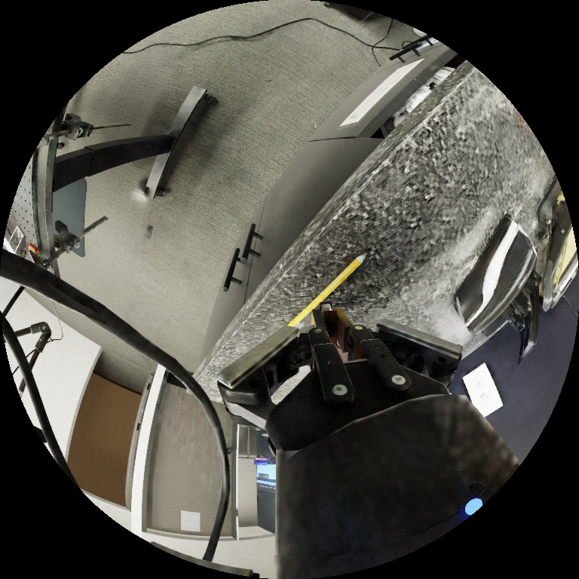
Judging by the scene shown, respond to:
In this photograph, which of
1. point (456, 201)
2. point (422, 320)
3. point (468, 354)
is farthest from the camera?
point (468, 354)

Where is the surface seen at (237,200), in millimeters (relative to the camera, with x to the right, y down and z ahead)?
(-266, -461, 938)

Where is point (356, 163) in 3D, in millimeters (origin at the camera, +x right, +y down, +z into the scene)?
(79, -150, 196)

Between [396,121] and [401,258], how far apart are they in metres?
0.264

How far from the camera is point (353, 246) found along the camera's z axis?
17.6cm

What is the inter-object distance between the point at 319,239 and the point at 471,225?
187 mm

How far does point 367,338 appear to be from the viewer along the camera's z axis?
0.362 feet

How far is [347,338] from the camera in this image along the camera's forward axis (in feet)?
0.433

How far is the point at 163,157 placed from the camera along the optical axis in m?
0.660

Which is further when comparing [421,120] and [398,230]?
[398,230]

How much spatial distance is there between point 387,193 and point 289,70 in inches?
38.23

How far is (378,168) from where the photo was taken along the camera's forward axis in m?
0.128

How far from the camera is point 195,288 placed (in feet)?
4.295

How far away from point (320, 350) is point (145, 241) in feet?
4.497

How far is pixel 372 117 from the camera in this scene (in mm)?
217

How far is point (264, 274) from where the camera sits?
0.296m

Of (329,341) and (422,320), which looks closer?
(329,341)
